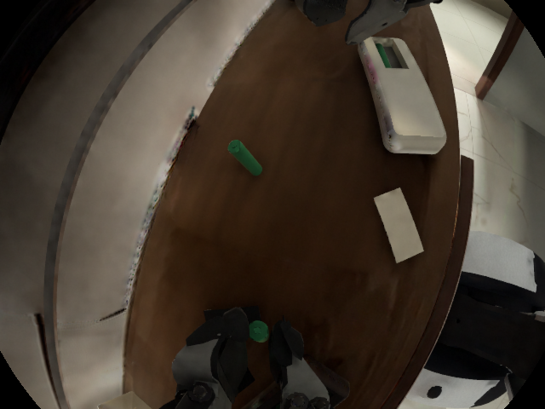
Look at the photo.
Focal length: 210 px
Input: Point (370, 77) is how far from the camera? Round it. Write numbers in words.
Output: six inches
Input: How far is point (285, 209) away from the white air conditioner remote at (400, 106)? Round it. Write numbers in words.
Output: five inches
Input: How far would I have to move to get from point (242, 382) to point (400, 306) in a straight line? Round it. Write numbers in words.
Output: five inches
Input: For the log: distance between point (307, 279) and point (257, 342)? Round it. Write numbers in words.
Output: three inches
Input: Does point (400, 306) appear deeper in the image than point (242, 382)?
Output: yes
